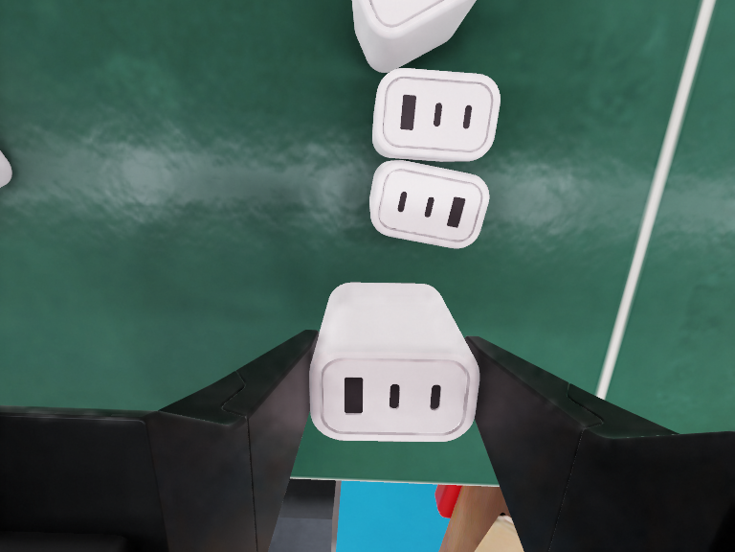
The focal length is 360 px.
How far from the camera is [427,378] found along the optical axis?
9.2 centimetres

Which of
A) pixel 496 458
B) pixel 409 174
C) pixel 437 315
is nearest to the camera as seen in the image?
pixel 496 458

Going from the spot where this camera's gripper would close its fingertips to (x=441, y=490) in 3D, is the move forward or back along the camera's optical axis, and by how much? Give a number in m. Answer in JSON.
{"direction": "forward", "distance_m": 0.531}

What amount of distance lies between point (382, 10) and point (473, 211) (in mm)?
75

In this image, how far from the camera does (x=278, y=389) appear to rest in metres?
0.070

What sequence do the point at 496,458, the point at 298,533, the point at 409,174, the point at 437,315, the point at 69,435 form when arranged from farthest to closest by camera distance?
the point at 298,533 → the point at 409,174 → the point at 437,315 → the point at 496,458 → the point at 69,435

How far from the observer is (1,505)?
1.44 inches

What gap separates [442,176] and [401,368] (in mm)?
78

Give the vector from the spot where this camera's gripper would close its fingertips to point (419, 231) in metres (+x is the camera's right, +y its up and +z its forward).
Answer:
(0.015, 0.040, 0.032)

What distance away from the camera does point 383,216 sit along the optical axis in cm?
14.0

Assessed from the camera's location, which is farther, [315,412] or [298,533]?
[298,533]

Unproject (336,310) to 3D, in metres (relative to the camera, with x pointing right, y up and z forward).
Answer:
(-0.010, -0.011, 0.112)

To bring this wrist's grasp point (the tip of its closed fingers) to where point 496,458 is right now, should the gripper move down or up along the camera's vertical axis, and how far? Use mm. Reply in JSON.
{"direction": "down", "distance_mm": 21}

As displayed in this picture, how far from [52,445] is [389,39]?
0.450 feet

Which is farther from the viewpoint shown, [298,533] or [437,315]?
[298,533]

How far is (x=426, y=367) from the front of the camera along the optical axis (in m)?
0.091

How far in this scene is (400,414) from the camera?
0.312 feet

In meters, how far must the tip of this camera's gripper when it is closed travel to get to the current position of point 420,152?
0.073

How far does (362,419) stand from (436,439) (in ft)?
0.069

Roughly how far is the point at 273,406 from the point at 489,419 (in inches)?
2.08

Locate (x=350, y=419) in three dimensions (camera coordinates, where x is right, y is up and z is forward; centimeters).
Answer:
(-0.4, -3.8, 9.5)

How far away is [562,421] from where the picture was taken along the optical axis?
6.2cm

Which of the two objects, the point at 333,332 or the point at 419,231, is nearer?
the point at 333,332

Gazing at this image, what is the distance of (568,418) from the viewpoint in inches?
2.39

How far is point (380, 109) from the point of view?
5.03 inches

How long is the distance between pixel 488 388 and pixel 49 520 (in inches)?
3.19

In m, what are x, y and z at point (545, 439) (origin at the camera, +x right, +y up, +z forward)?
(0.033, -0.030, 0.067)
